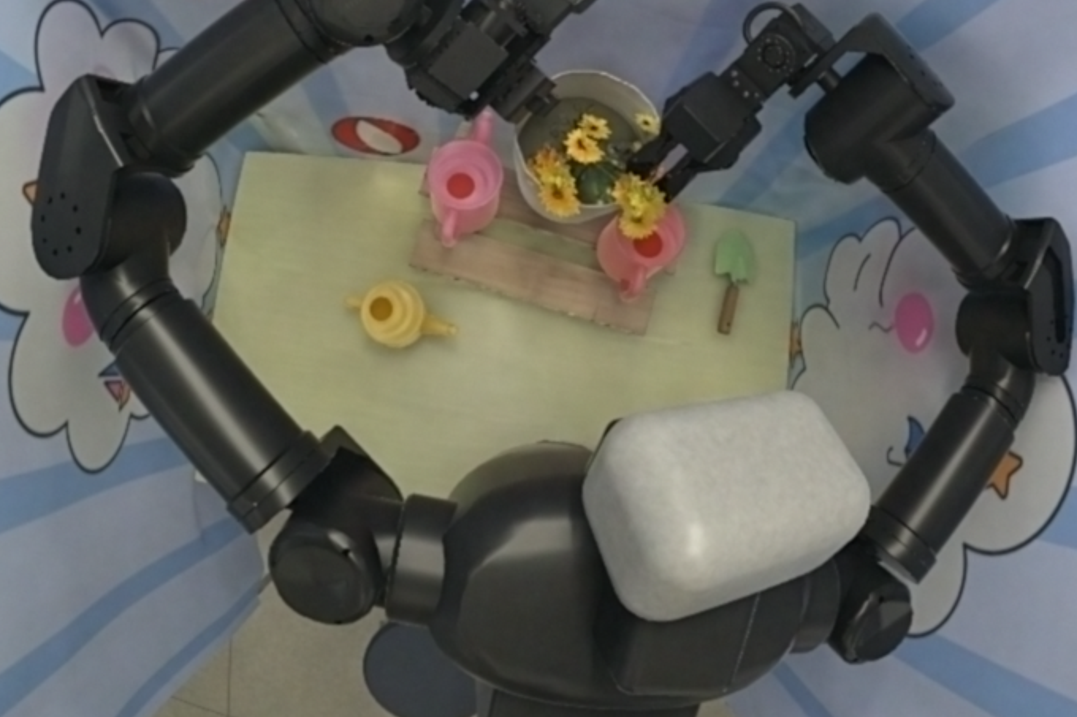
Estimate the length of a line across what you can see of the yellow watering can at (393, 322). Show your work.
True size ~ 9.3 cm
Opposite edges: (377, 341), (419, 294)
Size in pixels = sqrt((419 - 377)**2 + (341 - 294)**2) = 63 px
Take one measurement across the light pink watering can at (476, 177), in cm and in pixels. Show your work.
True size ~ 9.7 cm
Opposite edges: (429, 186), (503, 172)
Size in pixels = sqrt((503 - 429)**2 + (186 - 172)**2) = 75 px
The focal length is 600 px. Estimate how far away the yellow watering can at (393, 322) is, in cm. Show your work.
Depth = focal length * true size / size in pixels = 600 * 9.3 / 63 = 88.6 cm
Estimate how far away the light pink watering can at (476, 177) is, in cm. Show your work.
Depth = focal length * true size / size in pixels = 600 * 9.7 / 75 = 77.6 cm
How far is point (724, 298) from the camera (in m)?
1.010
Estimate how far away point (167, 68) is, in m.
0.335
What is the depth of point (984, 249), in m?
0.401
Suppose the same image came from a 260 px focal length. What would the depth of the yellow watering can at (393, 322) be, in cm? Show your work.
Depth = focal length * true size / size in pixels = 260 * 9.3 / 63 = 38.4 cm
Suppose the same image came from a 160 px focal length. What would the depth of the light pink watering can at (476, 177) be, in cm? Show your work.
Depth = focal length * true size / size in pixels = 160 * 9.7 / 75 = 20.7 cm
